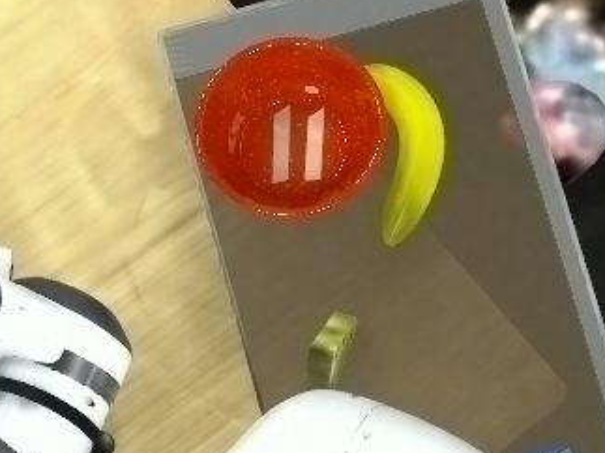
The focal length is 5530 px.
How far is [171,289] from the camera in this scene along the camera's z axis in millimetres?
4595

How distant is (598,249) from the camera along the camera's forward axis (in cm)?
568.5

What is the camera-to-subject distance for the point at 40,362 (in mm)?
4247

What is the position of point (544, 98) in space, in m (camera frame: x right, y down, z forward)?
(0.249, -0.132, 5.690)

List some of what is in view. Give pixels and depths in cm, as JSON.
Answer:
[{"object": "yellow toy banana", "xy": [399, 199], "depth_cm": 457.6}, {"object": "red bowl", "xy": [278, 154], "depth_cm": 462.7}]

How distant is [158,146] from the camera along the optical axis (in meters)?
4.64

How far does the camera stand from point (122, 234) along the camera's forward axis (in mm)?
4614

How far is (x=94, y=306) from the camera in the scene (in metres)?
4.28

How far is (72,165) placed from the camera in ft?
15.21

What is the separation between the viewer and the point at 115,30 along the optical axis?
4679 mm
